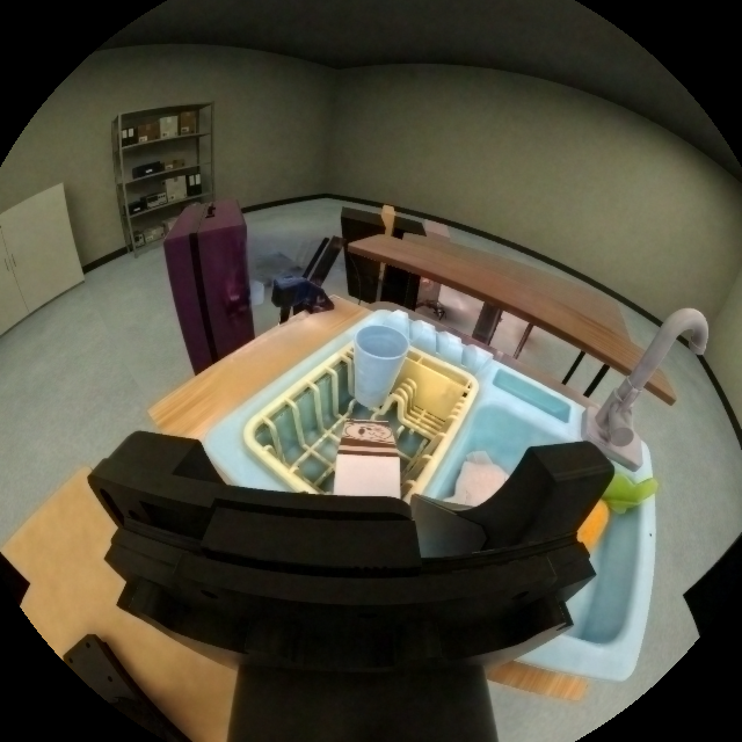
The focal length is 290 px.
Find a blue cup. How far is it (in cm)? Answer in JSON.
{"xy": [386, 359], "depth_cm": 23.0}
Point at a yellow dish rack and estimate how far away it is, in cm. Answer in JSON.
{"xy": [441, 399], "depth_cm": 27.7}
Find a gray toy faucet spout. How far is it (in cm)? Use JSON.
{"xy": [666, 340], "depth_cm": 15.5}
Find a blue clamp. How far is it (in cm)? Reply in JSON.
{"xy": [285, 296], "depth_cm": 42.2}
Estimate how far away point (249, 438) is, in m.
0.196
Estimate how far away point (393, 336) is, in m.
0.266
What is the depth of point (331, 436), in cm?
27.0
